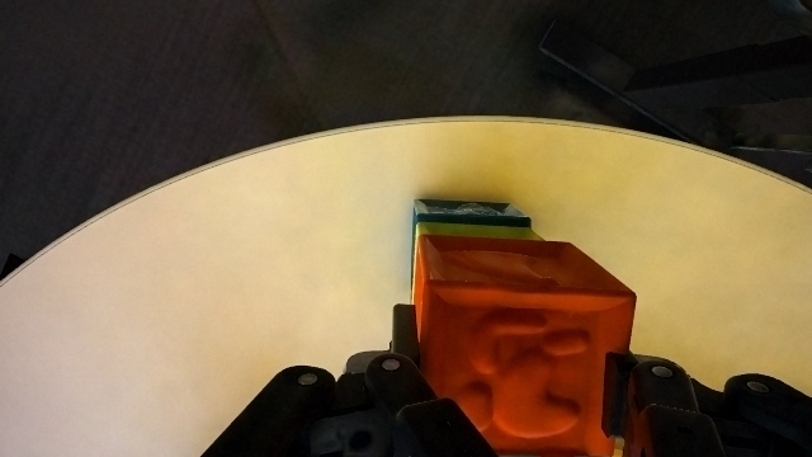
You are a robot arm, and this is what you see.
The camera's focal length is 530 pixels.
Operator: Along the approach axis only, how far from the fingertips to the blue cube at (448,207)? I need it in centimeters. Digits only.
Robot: 13.1
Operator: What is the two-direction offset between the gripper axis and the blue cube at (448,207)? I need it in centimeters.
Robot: 0.5 to the left, then 1.4 up
